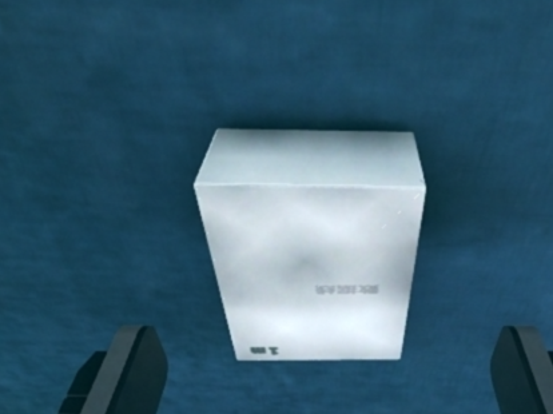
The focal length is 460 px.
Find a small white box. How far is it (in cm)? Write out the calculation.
Pixel: (342, 257)
Edges: (208, 243), (416, 247)
Apparent span = √((416 - 208)² + (247 - 243)²) = 208 px
Real span ≈ 5.4 cm
Depth = focal length · real span / apparent span = 460 · 5.4 / 208 = 11.9 cm
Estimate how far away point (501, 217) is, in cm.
14.7
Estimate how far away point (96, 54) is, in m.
0.115
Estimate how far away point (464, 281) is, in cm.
16.7
